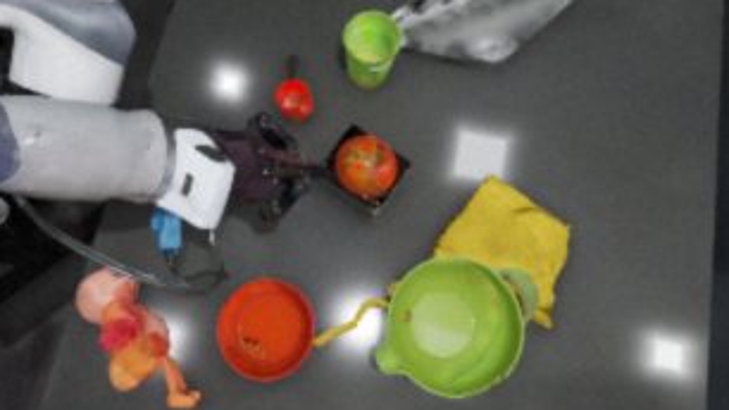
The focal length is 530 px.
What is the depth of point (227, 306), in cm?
76.2
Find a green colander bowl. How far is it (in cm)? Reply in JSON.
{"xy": [453, 330], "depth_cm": 80.1}
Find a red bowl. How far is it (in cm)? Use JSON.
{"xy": [260, 303], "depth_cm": 79.9}
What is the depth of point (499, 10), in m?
0.909
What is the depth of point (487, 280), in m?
0.769
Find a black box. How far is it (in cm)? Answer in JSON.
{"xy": [372, 179], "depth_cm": 74.7}
